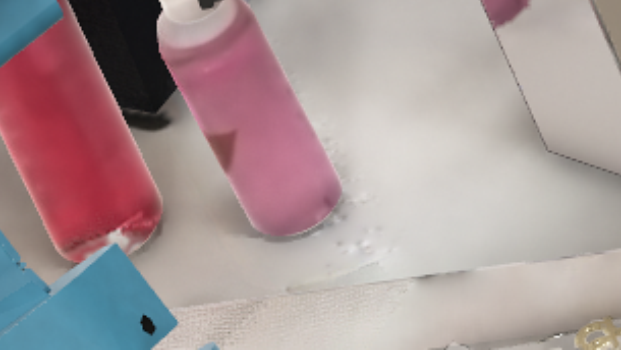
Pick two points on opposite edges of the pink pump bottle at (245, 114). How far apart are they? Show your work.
Actual span ≈ 3.3 cm
Edges: (205, 136), (294, 89)
Span in the image = √((294 − 205)² + (136 − 89)²) = 101 px
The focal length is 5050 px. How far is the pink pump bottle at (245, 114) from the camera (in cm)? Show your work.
Distance from the camera = focal length × actual span / span in the image = 5050 × 3.3 / 101 = 165.0 cm
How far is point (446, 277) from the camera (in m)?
1.585
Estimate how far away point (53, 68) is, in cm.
164.3
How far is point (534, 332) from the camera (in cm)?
159.3
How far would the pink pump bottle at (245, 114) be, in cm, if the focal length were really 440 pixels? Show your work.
Distance from the camera = focal length × actual span / span in the image = 440 × 3.3 / 101 = 14.4 cm
